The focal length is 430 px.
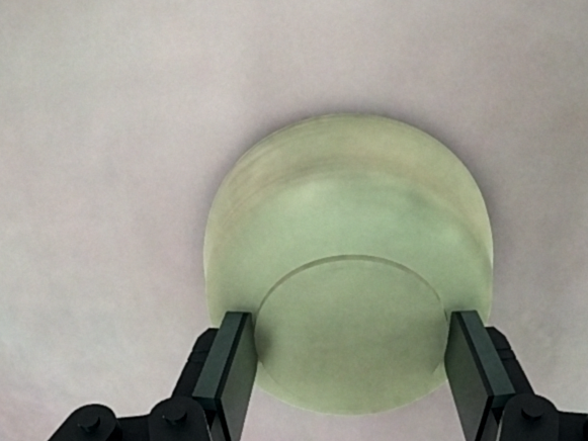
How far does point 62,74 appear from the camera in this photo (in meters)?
0.154

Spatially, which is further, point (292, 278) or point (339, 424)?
point (339, 424)

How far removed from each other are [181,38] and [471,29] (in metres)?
0.106

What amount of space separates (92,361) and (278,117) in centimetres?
16.9

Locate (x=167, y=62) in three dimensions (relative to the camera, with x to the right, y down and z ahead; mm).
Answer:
(-49, -58, 149)

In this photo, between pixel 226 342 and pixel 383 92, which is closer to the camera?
pixel 226 342

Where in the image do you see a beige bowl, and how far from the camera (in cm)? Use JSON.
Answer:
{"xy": [378, 278], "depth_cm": 11.0}

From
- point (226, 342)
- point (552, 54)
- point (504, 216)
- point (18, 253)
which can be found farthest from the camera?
point (18, 253)

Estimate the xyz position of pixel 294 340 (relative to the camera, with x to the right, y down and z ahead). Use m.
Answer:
(0.000, 0.035, 0.120)

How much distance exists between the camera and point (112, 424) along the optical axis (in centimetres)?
7.7

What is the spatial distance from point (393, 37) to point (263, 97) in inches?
2.01

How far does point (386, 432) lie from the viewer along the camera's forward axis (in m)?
0.209

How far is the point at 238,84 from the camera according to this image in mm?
149

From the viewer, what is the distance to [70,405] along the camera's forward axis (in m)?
0.233

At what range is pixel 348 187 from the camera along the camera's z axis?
0.370 ft

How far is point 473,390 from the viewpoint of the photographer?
91 mm

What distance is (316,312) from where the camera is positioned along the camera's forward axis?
0.380 ft

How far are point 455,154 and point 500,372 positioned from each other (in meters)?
0.089
